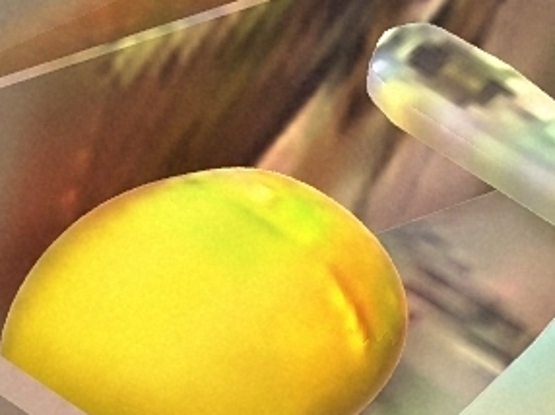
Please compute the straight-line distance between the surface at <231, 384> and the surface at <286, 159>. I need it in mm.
75

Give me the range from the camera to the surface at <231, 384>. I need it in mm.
650

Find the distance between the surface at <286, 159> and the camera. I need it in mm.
712

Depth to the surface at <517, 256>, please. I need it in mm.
733

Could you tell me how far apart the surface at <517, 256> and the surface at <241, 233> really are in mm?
91

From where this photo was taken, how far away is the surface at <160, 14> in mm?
677

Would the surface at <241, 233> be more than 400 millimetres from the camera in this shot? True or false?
True.

